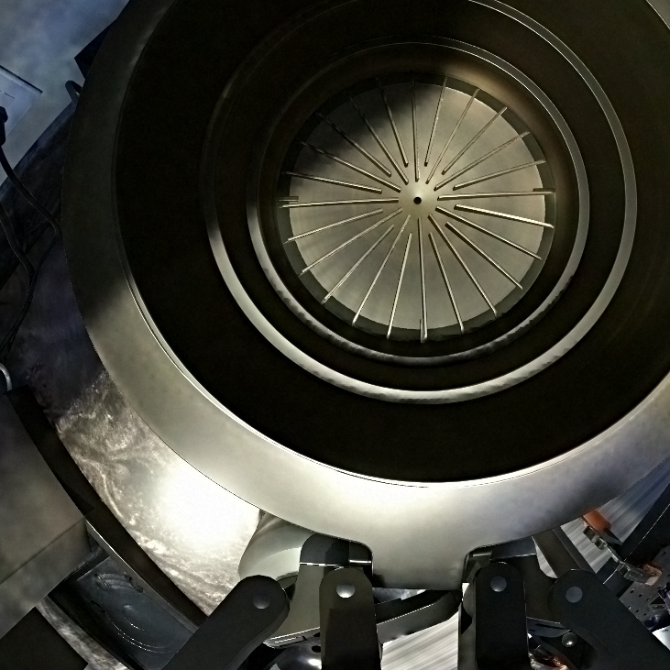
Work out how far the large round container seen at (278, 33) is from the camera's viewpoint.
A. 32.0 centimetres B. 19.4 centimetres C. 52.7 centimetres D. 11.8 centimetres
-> D.
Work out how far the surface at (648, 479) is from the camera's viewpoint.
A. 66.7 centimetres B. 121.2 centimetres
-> B.
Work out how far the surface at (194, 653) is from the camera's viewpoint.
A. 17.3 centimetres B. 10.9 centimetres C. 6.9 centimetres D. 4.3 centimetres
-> C.
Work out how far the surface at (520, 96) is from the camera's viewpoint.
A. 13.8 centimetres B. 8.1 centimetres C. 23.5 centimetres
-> A.
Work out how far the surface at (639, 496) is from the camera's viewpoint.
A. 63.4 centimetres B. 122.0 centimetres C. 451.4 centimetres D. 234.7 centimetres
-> B.
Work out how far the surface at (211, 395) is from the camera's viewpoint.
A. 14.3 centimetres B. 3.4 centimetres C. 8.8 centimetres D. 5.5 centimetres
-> C.
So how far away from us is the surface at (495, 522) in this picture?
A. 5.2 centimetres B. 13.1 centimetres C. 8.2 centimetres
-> C.
